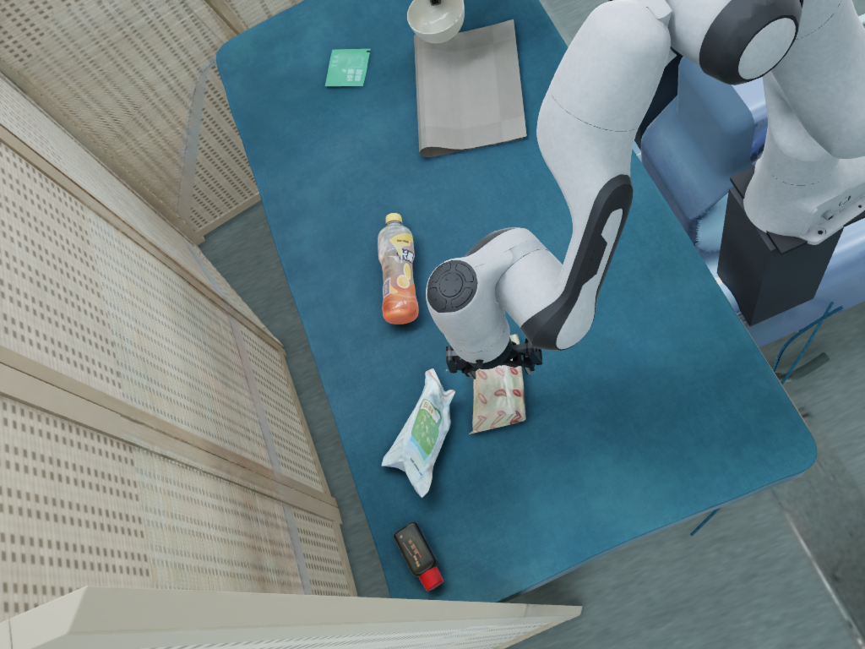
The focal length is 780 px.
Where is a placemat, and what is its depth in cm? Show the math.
Pixel: (481, 110)
Edge pixels: (416, 94), (520, 82)
Apparent size = sqrt((520 - 416)^2 + (94 - 82)^2) = 105 px
Actual size: about 21.2 cm
Distance = focal length * actual size / apparent size = 780 * 21.2 / 105 = 157.5 cm
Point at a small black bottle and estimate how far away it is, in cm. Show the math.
Pixel: (412, 553)
Edge pixels: (403, 527), (427, 571)
Apparent size = sqrt((427 - 403)^2 + (571 - 527)^2) = 50 px
Actual size: about 8.0 cm
Distance = focal length * actual size / apparent size = 780 * 8.0 / 50 = 124.8 cm
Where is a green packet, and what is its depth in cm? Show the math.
Pixel: (347, 70)
Edge pixels: (328, 67), (366, 67)
Apparent size = 366 - 328 = 38 px
Actual size: about 8.7 cm
Distance = focal length * actual size / apparent size = 780 * 8.7 / 38 = 178.6 cm
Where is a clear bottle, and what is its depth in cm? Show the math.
Pixel: (396, 249)
Edge pixels: (393, 220), (401, 324)
Apparent size = sqrt((401 - 393)^2 + (324 - 220)^2) = 104 px
Actual size: about 20.6 cm
Distance = focal length * actual size / apparent size = 780 * 20.6 / 104 = 154.5 cm
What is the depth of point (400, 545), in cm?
127.3
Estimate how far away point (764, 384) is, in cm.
124.8
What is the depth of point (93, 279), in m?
1.406
